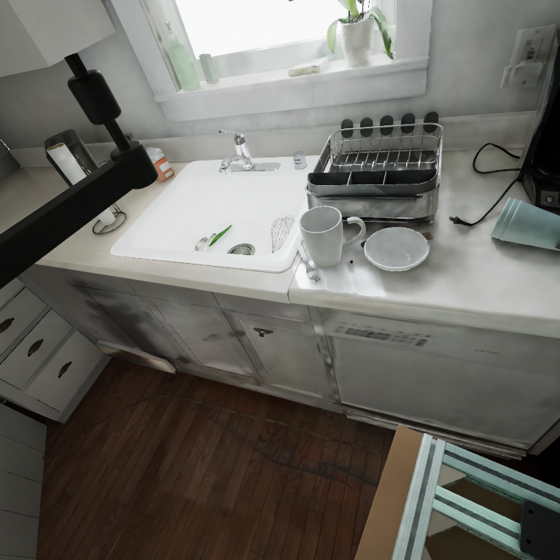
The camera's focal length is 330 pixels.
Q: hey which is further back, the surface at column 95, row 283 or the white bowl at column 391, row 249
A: The surface at column 95, row 283.
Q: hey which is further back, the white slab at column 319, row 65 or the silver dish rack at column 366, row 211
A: The white slab.
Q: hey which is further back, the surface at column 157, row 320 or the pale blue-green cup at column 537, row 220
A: The surface at column 157, row 320.
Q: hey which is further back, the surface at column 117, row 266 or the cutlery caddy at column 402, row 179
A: The surface at column 117, row 266.
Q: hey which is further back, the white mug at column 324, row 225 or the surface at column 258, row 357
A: The surface at column 258, row 357.
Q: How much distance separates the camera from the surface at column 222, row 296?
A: Approx. 98.8 cm.
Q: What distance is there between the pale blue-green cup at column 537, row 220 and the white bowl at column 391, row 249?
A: Approx. 29.1 cm.
